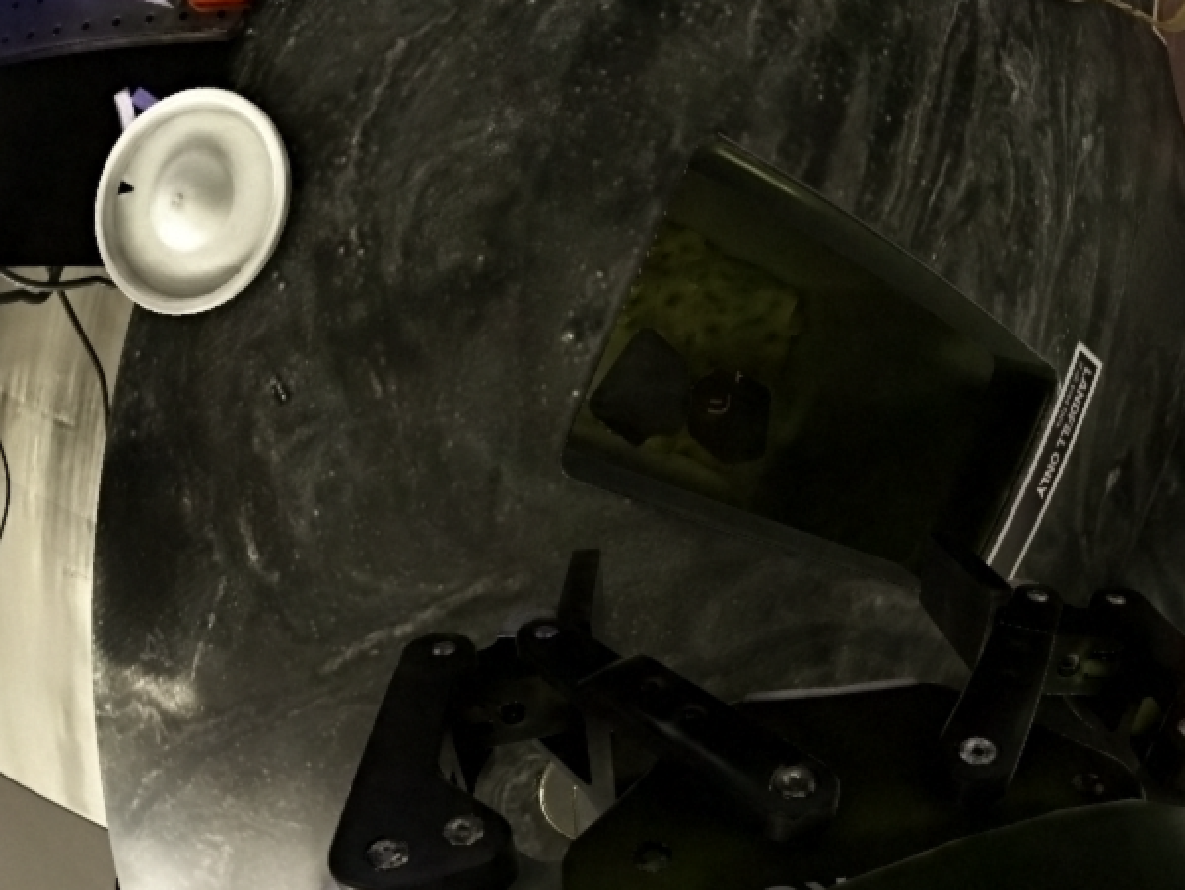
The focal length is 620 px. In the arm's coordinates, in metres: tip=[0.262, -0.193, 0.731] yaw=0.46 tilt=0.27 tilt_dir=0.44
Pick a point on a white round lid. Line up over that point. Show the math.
White round lid: pixel (196, 237)
Spot straight below the gripper: (534, 333)
Error right in the image ≈ -0.173 m
Error up in the image ≈ 0.105 m
Image right, in the arm's axes = (cos(yaw), sin(yaw)) = (cos(0.46), sin(0.46)) = (0.896, 0.444)
Image up, in the arm's axes = (-sin(yaw), cos(yaw)) = (-0.444, 0.896)
Move = error right · image right + error up · image up = -0.173 · (0.896, 0.444) + 0.105 · (-0.444, 0.896) = (-0.202, 0.017) m
Goal = tip + move = (0.262, -0.193) + (-0.202, 0.017) = (0.060, -0.176) m
Distance to move = √((-0.202)² + 0.017²) = 0.203 m
Lined up already (within 0.02 m)? 0.203 ≥ 0.02, so no
